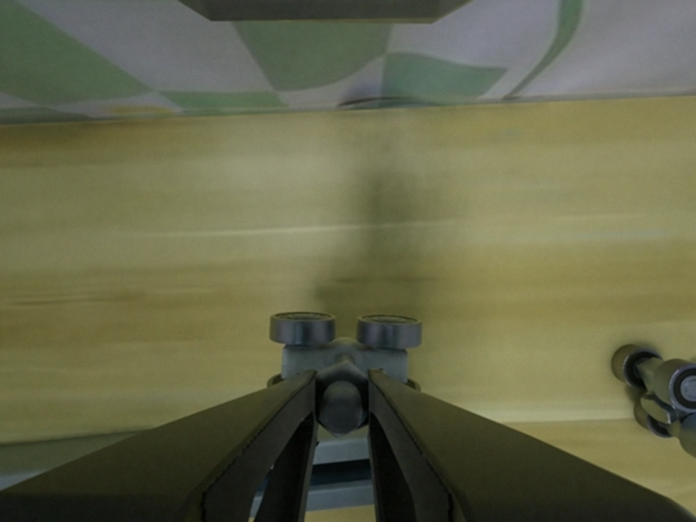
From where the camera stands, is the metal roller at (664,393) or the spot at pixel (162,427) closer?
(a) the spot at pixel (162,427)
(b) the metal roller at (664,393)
(a)

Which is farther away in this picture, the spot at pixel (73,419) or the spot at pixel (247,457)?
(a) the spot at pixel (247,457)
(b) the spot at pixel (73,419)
(b)

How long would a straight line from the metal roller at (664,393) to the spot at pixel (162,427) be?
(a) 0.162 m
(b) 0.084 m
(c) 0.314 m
(c)

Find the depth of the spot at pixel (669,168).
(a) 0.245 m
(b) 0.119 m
(a)

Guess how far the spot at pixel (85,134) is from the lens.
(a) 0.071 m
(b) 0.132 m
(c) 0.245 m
(c)

